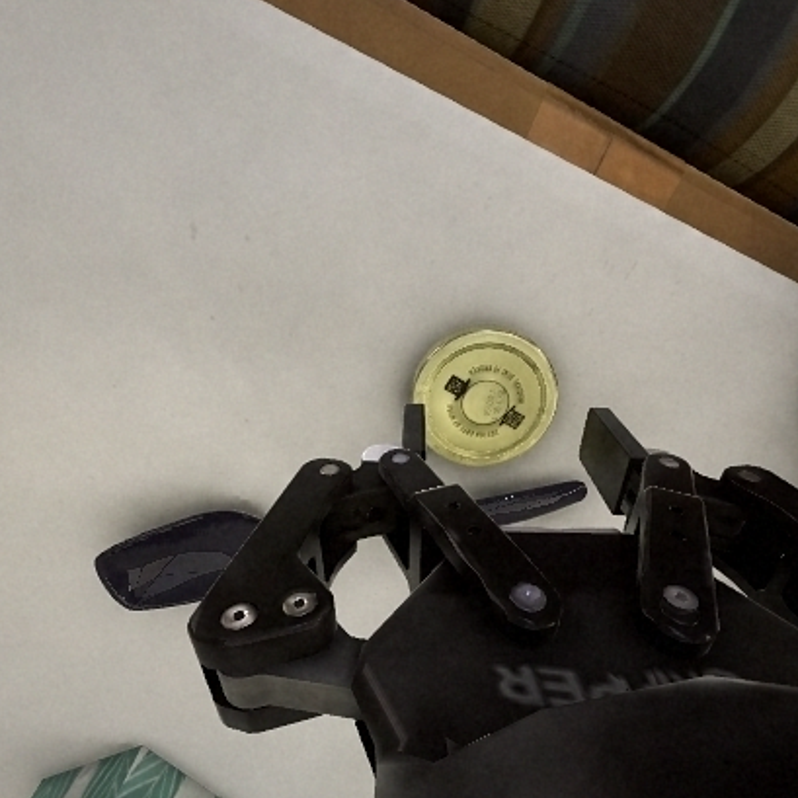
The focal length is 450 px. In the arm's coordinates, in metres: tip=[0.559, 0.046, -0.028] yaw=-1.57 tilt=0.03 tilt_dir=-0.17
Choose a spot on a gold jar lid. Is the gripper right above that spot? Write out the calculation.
Gold jar lid: pixel (480, 383)
Spot straight below the gripper: (489, 392)
Offset right in the image: about -0.004 m
Offset up in the image: about 0.004 m
Image right, in the arm's axes = (cos(yaw), sin(yaw)) = (cos(-1.57), sin(-1.57)) = (0.001, -1.000)
Image up, in the arm's axes = (-sin(yaw), cos(yaw)) = (1.000, 0.001)
Move = offset right * image right + offset up * image up = -0.004 * (0.001, -1.000) + 0.004 * (1.000, 0.001) = (0.004, 0.004) m
Target = tip + move = (0.559, 0.046) + (0.004, 0.004) = (0.563, 0.050) m
Length of the move = sqrt(0.004^2 + 0.004^2) = 0.006 m
Lined up (within 0.02 m)? 0.006 < 0.02, so yes
